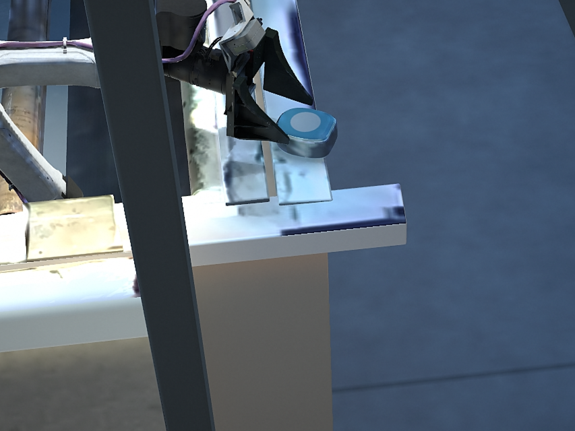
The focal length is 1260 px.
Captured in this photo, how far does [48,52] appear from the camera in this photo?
1751 millimetres

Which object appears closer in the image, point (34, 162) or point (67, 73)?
point (67, 73)

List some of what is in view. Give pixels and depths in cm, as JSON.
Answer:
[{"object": "small rounded container", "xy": [315, 143], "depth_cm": 177.5}]

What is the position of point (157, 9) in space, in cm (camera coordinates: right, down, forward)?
(-17.8, -28.1, 172.1)

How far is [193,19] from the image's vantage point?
171.8 cm

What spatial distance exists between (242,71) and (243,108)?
0.061 m

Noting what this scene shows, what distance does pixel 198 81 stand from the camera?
177.6 centimetres

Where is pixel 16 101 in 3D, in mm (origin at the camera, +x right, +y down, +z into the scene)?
(-507, -214, 2356)

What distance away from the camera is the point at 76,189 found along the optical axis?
198.3cm

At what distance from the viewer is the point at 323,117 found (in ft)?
5.914

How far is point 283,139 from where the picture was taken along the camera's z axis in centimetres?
176.1

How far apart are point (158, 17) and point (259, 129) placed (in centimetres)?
20.7

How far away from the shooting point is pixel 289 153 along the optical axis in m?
1.803

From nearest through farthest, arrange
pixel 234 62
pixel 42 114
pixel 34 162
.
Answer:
pixel 234 62, pixel 34 162, pixel 42 114

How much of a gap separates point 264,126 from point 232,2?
0.177 meters

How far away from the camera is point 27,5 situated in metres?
2.566

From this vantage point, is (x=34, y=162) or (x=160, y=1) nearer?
(x=160, y=1)

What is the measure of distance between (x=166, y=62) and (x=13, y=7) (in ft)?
3.171
